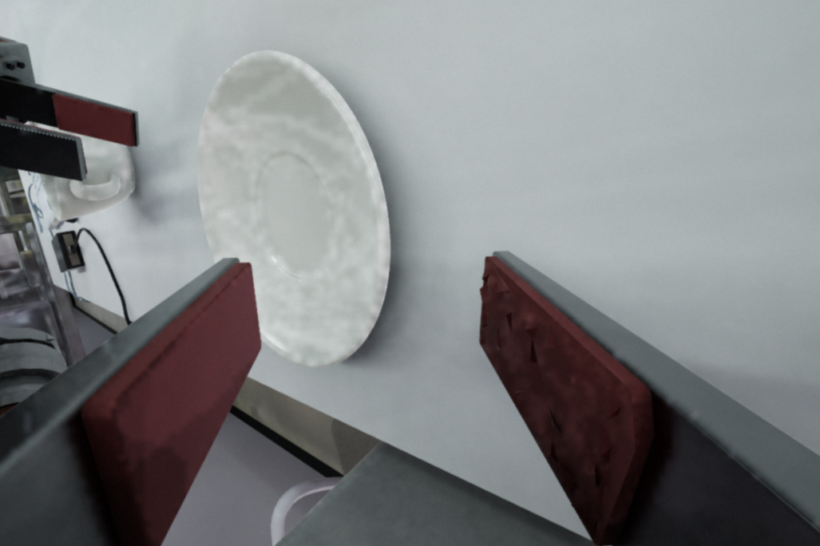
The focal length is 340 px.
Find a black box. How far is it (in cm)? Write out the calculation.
Position in the image: (71, 259)
Edges: (61, 232), (73, 269)
Apparent span = sqrt((73 - 61)^2 + (269 - 232)^2) = 39 px
Physical span: about 7.9 cm
Distance from the camera = focal length * physical span / apparent span = 340 * 7.9 / 39 = 68.9 cm
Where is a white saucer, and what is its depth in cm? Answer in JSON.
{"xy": [311, 243], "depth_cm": 17.2}
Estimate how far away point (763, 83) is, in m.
0.07
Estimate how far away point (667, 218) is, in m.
0.08
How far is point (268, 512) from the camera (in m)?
1.49
